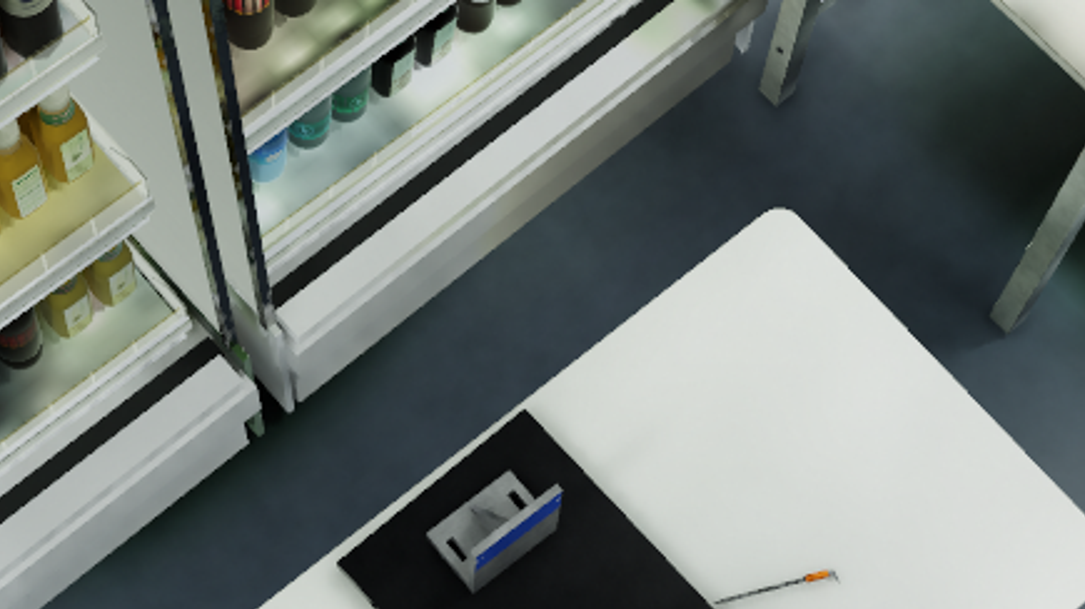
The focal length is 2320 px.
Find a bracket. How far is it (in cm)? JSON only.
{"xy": [482, 540], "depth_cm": 257.8}
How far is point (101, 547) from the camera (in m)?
3.30
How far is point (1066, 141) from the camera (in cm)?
363.4
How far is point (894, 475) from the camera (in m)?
2.67
